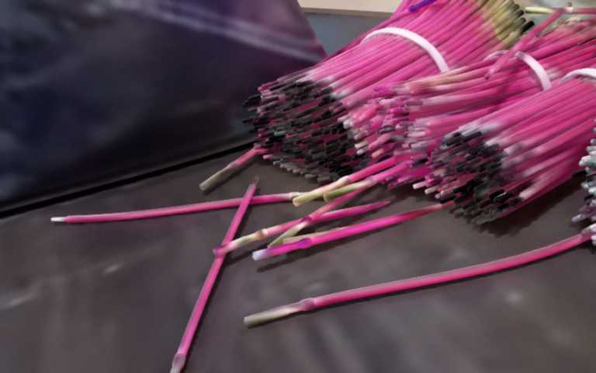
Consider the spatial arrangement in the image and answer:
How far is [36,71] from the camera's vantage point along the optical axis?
20.5 cm

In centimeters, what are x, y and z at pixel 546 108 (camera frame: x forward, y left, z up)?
(18.3, -6.5, 2.0)

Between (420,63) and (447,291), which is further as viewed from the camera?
(420,63)

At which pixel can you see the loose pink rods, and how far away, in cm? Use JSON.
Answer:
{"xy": [302, 241], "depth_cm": 17.9}

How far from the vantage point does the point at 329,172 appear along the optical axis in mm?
210

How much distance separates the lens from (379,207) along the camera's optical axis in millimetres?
199

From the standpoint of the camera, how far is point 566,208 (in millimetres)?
184

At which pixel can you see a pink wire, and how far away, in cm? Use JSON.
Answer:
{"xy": [285, 309], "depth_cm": 15.9}

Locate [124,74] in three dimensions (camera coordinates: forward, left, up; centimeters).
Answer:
(21.3, 5.3, 3.4)

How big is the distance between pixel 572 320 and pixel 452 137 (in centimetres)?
5.8

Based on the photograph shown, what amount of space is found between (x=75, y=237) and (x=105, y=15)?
0.216 feet

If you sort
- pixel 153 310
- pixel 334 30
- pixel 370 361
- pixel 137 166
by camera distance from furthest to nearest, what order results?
pixel 334 30, pixel 137 166, pixel 153 310, pixel 370 361

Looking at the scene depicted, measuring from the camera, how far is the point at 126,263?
0.627 feet

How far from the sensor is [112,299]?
17.7cm

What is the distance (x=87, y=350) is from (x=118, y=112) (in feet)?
0.28

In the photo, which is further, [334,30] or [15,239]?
[334,30]

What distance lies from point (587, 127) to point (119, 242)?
0.13 metres

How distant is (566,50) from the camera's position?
225mm

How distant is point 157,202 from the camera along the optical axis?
221 millimetres
